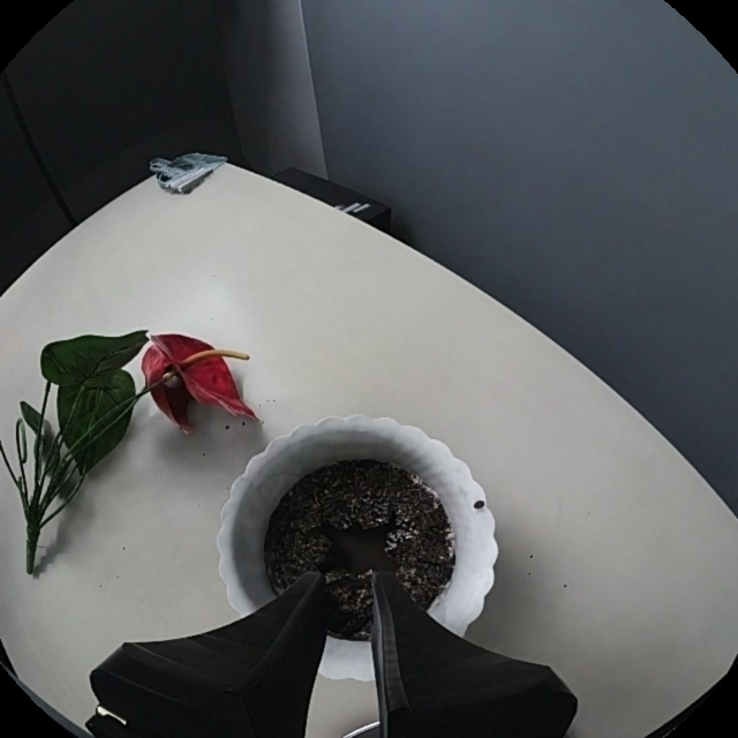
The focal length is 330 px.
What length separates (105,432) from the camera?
0.220 meters

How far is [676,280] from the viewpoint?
340mm

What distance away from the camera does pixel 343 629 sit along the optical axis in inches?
2.78

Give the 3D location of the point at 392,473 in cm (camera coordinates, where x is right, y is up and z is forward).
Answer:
(1.3, -5.6, 16.8)

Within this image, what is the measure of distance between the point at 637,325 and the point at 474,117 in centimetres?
47.8

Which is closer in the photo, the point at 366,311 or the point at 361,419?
the point at 361,419

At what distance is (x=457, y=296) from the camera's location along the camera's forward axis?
0.308 meters

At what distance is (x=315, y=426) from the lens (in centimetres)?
15.1

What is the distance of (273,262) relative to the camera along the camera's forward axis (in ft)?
1.113

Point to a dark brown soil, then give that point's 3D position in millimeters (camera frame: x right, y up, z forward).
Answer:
(439, 517), at (37, -78, 156)

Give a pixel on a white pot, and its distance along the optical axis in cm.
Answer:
(476, 539), 12.7 cm

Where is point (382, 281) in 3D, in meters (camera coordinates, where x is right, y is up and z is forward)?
(0.013, 0.087, 0.319)

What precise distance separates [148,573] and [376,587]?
0.225m

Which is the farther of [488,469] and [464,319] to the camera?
[464,319]

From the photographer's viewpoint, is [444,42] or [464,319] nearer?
[464,319]

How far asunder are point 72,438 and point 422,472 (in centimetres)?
28.7

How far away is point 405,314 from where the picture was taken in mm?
297

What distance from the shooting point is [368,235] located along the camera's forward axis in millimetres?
360

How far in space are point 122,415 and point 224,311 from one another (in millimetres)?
143

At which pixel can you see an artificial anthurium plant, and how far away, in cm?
[95,392], 21.5 cm
